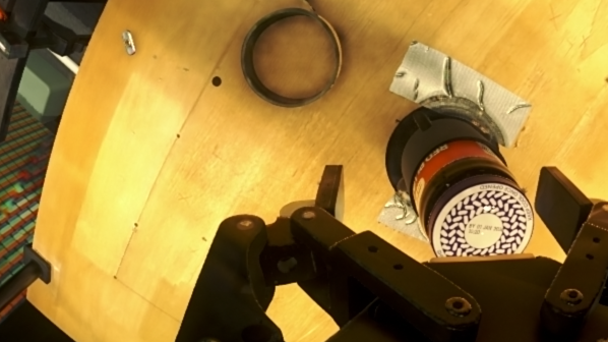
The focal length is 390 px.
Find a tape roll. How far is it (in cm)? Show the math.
Pixel: (246, 61)
Edge pixels: (291, 8), (291, 107)
Apparent size = 107 - 8 = 99 px
Physical size ~ 8.1 cm
Depth = focal length * physical size / apparent size = 390 * 8.1 / 99 = 31.9 cm
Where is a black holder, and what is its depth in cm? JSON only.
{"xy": [431, 125], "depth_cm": 31.4}
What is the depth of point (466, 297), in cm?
7.4
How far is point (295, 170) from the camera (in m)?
0.352
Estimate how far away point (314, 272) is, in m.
0.115
